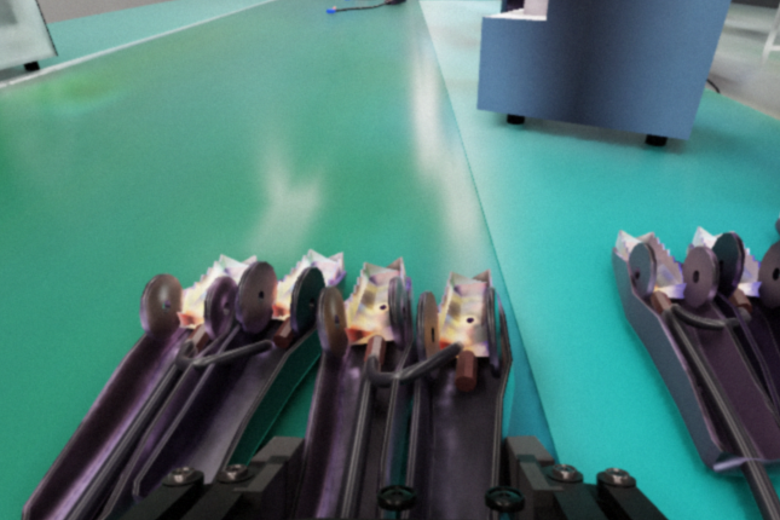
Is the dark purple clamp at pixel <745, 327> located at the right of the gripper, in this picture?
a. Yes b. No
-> a
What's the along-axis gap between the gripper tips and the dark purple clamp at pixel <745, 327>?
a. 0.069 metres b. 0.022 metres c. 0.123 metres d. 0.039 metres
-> d
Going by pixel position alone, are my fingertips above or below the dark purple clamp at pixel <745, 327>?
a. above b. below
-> b
